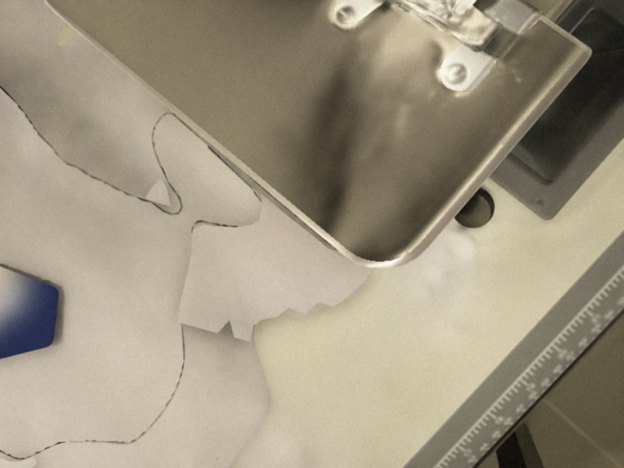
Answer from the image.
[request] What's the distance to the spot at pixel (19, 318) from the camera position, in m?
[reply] Close to 0.353 metres.
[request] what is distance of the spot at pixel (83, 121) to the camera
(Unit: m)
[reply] Around 0.367 metres.
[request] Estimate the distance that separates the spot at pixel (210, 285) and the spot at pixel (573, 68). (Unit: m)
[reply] Around 0.214 metres.
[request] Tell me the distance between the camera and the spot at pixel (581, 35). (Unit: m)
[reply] I'd estimate 0.371 metres.
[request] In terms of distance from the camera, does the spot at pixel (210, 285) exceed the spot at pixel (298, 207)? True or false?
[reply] True.
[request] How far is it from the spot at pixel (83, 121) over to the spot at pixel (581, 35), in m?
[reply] Estimated: 0.327 metres.
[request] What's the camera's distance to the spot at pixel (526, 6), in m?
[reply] It's about 0.206 metres away.
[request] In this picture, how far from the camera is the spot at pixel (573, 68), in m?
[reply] 0.203 metres.
